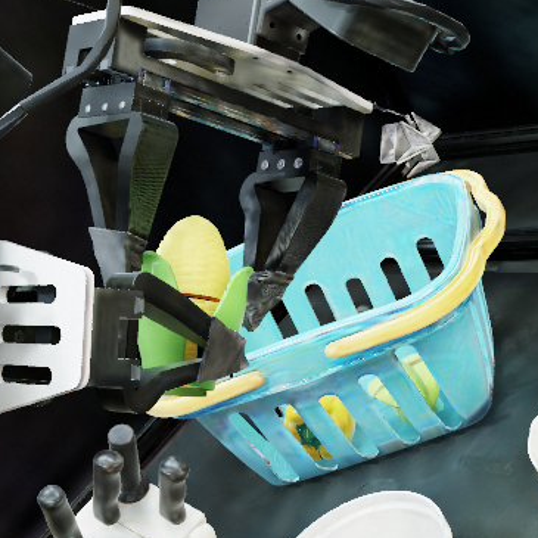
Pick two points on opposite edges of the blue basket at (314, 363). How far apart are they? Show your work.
Actual span ≈ 25.5 cm
Edge pixels: (258, 474), (504, 212)
Span in pixels = √((504 - 258)² + (474 - 212)²) = 359 px
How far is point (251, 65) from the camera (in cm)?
59.3
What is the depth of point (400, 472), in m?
0.916
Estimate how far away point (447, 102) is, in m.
1.305
